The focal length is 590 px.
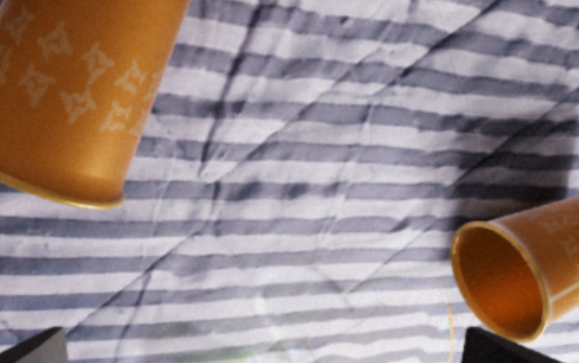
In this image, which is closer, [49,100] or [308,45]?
[49,100]

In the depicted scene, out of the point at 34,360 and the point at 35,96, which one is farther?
the point at 35,96

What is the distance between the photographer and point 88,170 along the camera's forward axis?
0.617ft

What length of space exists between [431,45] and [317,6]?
0.07 m

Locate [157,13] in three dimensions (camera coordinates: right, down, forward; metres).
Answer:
(-0.042, -0.054, 0.187)

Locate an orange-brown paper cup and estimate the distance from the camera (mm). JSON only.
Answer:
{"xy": [93, 60], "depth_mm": 178}

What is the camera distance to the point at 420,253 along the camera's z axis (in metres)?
0.37

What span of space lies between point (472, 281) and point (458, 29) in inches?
6.31

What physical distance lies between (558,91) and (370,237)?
0.435ft

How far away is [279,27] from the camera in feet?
0.85

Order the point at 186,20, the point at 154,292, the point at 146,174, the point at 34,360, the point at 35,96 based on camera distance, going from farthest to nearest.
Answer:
the point at 154,292
the point at 146,174
the point at 186,20
the point at 35,96
the point at 34,360

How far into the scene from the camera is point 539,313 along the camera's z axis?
0.36 m

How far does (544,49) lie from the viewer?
32.5 centimetres

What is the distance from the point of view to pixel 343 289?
0.35m

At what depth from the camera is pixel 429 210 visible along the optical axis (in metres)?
0.35

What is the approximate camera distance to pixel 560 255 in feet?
1.07

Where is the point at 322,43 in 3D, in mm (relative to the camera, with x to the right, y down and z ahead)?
(15, -63, 273)

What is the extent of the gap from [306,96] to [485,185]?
13.8 cm
